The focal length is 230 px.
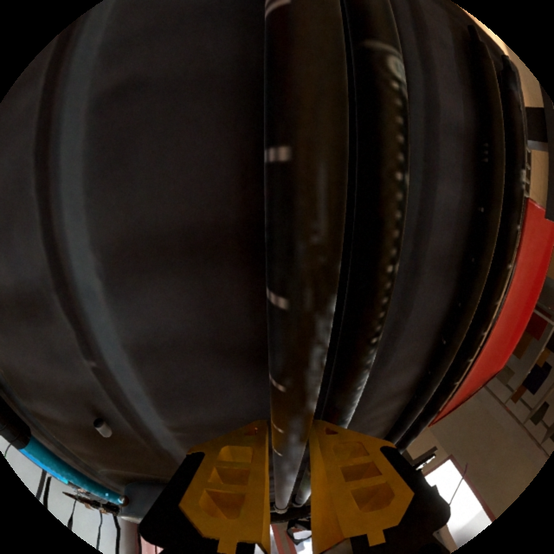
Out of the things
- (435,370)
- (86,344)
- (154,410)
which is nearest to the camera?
(86,344)

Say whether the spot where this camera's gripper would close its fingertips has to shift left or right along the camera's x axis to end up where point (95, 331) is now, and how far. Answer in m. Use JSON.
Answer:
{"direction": "left", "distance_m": 0.072}

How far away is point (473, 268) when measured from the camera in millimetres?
82

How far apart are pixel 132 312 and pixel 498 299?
0.193 m

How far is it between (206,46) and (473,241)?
0.134m

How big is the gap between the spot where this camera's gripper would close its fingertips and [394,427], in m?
0.125

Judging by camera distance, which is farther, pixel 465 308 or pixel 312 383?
pixel 465 308

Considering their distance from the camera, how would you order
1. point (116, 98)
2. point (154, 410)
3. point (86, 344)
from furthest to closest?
point (154, 410), point (86, 344), point (116, 98)

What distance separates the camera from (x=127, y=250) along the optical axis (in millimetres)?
55

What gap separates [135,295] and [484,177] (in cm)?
15.2

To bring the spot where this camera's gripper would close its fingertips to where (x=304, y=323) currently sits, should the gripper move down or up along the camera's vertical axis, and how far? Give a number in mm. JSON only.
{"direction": "up", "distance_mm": 59}

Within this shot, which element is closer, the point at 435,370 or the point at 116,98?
the point at 116,98

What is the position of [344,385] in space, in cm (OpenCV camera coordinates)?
(2.6, 4.2, 7.8)

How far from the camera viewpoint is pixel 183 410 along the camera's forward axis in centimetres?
8.6

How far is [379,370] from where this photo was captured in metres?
0.104

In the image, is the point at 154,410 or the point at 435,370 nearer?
the point at 154,410

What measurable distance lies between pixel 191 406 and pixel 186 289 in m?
0.061

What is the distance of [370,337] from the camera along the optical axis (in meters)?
0.067

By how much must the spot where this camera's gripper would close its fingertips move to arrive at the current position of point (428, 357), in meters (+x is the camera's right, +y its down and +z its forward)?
(0.091, -0.016, 0.031)

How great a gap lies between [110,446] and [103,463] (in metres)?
0.059

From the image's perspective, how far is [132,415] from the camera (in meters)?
0.083

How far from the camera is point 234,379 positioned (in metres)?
0.083

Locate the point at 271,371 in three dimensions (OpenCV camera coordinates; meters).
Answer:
(-0.001, 0.025, 0.055)

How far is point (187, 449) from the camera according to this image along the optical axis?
4.07 inches

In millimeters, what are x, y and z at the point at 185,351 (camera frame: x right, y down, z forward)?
(-32, 26, 72)

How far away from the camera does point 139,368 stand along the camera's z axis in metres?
0.072

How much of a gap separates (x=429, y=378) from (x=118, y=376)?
0.173 m
